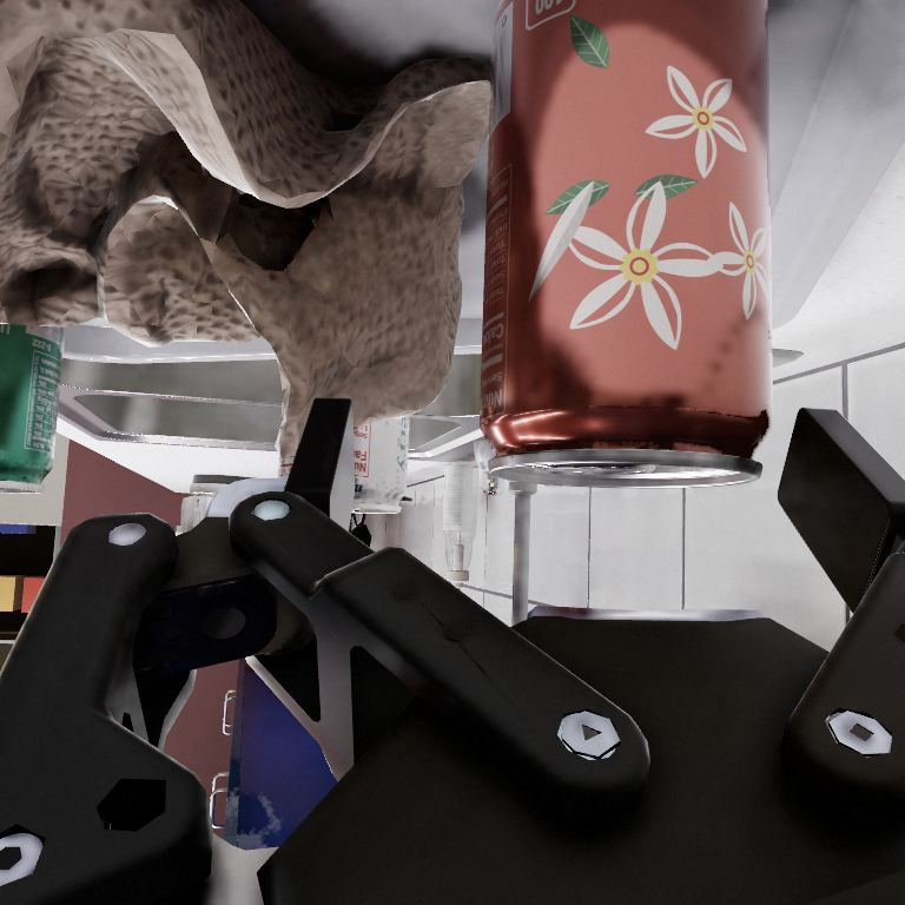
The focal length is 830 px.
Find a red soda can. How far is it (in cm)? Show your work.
Pixel: (658, 113)
Edge pixels: (485, 244), (770, 244)
Apparent size = 770 - 485 = 285 px
Real size ≈ 5.3 cm
Distance = focal length · real size / apparent size = 830 · 5.3 / 285 = 15.4 cm
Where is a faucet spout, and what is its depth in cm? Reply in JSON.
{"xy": [520, 559], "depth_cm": 88.2}
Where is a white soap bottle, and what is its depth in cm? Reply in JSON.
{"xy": [463, 481], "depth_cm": 126.1}
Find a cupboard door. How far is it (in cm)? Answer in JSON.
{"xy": [235, 793], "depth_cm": 140.9}
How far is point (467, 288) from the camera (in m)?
0.384
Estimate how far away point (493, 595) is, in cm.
123.7
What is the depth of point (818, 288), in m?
0.388
